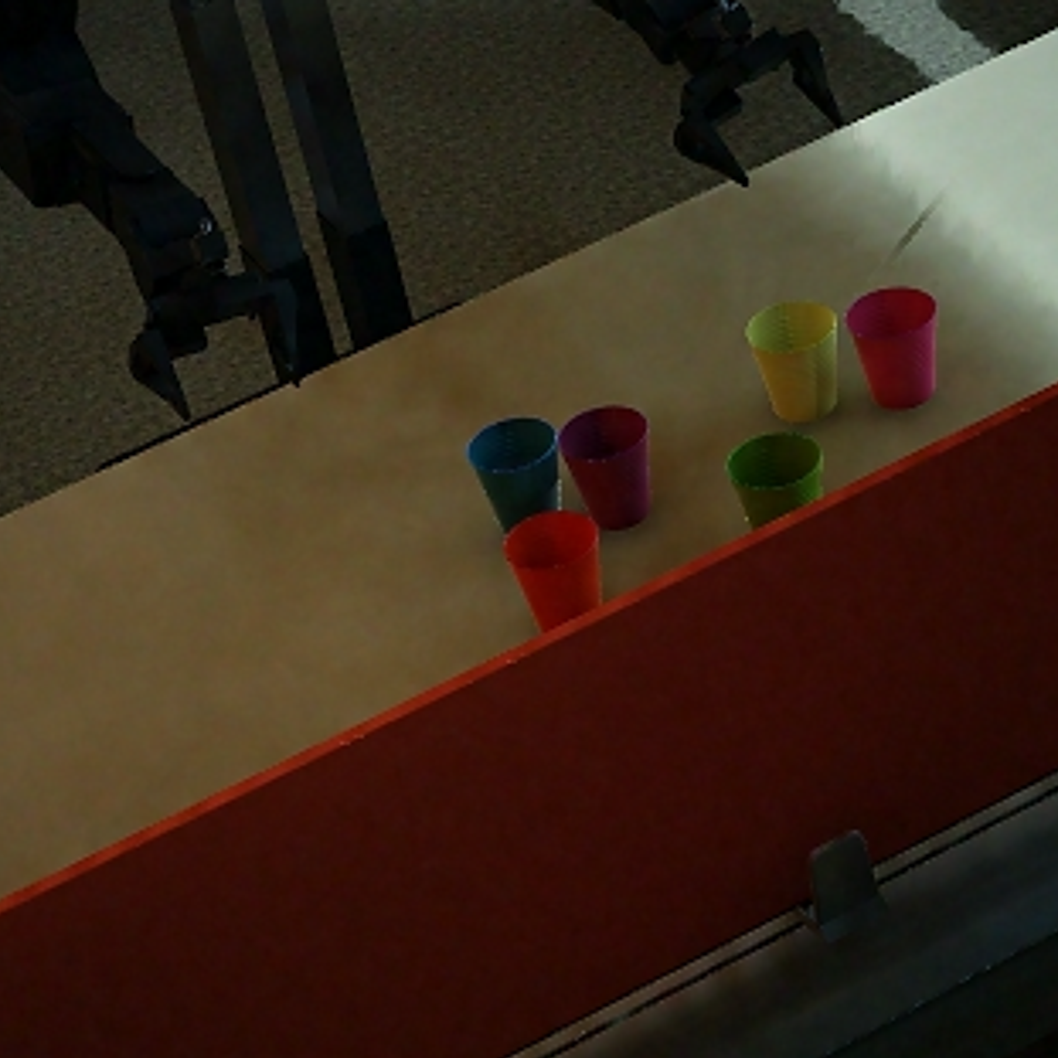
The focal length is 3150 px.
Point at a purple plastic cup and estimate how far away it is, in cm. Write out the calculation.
Location: (610, 430)
Opposite edges: (568, 467), (648, 467)
Size in the image = 648 - 568 = 80 px
Physical size ~ 6.7 cm
Depth = focal length * physical size / size in the image = 3150 * 6.7 / 80 = 263.8 cm
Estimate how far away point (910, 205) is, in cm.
291.2
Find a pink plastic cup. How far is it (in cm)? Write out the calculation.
Location: (886, 335)
Opposite edges: (889, 290), (889, 407)
Size in the image = 407 - 290 = 117 px
Physical size ~ 10.0 cm
Depth = focal length * physical size / size in the image = 3150 * 10.0 / 117 = 269.2 cm
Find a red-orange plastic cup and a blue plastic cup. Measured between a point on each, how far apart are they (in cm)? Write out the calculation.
Red-orange plastic cup: at (566, 559), depth ~ 254.1 cm
Blue plastic cup: at (498, 464), depth ~ 265.5 cm
Offset across the image ~ 9.3 cm
Depth offset = 265.5 - 254.1 = 11.4 cm
Distance = sqrt(offset across the image**2 + depth offset**2) = sqrt(9.3**2 + 11.4**2) = 14.7 cm
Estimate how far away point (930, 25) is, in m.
4.624
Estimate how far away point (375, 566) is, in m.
2.661
